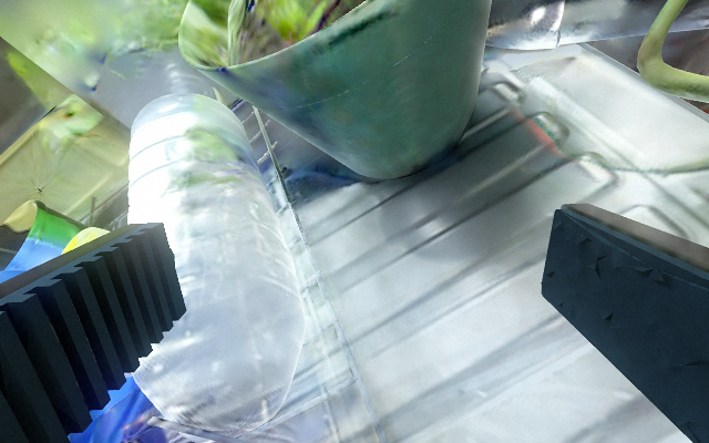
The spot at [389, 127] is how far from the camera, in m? About 0.138 m
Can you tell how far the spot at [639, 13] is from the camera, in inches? About 5.9 in
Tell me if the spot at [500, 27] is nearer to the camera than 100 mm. Nope
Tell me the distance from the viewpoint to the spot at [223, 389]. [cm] About 10.7 cm
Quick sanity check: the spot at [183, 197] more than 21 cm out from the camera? Nope
